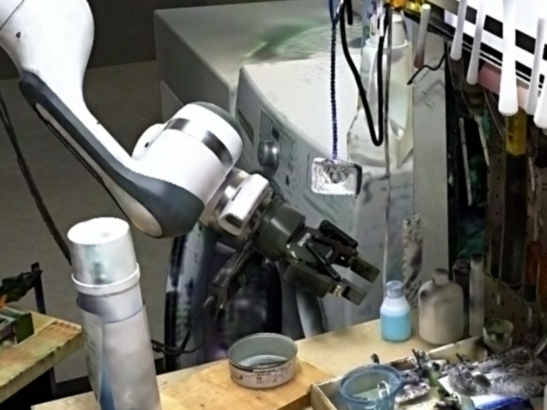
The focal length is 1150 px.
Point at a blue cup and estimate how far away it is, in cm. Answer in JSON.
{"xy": [366, 386], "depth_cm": 138.9}
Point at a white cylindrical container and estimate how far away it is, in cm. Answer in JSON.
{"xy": [104, 322], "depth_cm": 124.3}
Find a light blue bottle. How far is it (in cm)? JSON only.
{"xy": [399, 316], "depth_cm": 153.1}
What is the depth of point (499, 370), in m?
1.384
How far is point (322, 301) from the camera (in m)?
2.099
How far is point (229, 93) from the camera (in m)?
2.567
